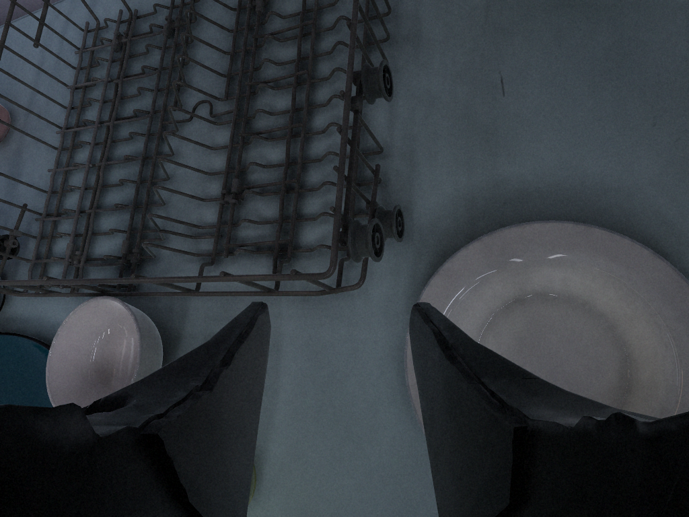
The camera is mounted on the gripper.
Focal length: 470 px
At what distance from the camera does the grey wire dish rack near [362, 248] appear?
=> 300 millimetres
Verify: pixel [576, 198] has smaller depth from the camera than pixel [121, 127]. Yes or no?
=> Yes
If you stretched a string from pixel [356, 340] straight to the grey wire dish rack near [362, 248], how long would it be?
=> 107 millimetres
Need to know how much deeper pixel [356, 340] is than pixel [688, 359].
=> 114 millimetres
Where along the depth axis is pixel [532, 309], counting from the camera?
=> 328 millimetres
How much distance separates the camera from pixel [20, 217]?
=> 543 millimetres
